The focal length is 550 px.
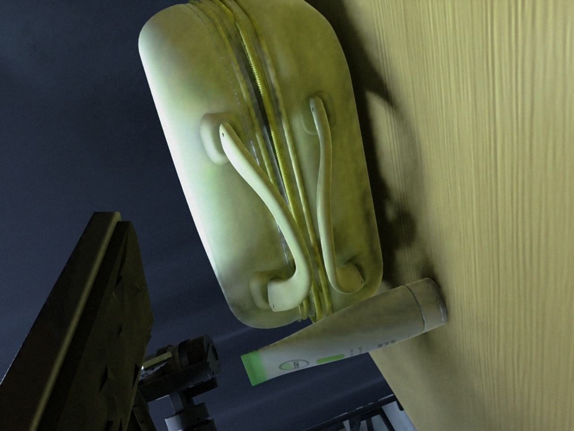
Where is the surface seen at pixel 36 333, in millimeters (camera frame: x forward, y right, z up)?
(68, -31, -14)

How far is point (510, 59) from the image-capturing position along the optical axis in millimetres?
239

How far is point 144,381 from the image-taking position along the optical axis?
839 millimetres

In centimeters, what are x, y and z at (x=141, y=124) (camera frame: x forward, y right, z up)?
(119.2, -31.3, 19.6)

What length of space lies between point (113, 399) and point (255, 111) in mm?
347

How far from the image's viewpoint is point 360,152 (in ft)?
1.451

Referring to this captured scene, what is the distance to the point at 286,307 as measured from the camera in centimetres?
42.8

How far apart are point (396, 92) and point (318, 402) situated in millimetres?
1598

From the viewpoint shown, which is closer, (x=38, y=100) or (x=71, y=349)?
(x=71, y=349)

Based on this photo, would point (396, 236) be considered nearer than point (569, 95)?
No

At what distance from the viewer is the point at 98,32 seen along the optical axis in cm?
107.4

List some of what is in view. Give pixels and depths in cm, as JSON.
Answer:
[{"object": "pale yellow toiletry case", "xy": [304, 208], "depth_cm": 43.2}, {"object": "white tube", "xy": [381, 330], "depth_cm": 39.5}]

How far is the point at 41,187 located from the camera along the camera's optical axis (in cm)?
118.1

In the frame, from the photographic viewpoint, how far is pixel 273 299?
1.455 ft

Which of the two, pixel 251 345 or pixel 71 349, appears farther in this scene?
pixel 251 345

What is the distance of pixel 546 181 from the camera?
0.242m

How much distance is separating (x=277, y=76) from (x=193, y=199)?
11.9 cm

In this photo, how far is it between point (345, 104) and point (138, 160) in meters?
0.892
